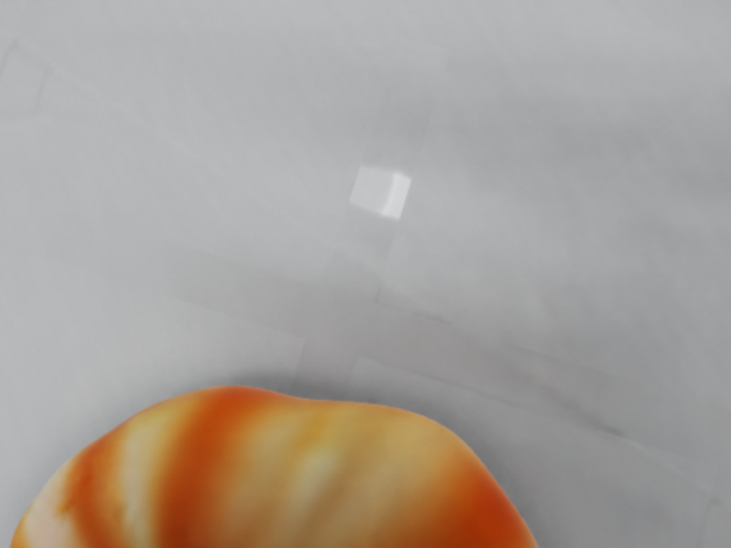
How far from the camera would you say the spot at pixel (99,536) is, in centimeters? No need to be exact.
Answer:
15 cm
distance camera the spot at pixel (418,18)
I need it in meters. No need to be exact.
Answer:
0.19 m
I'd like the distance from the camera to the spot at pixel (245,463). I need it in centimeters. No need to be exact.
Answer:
14 cm
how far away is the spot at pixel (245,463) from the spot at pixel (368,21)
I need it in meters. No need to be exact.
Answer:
0.11 m
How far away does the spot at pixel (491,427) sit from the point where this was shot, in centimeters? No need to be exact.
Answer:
18 cm
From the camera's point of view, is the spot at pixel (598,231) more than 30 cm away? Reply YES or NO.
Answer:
NO
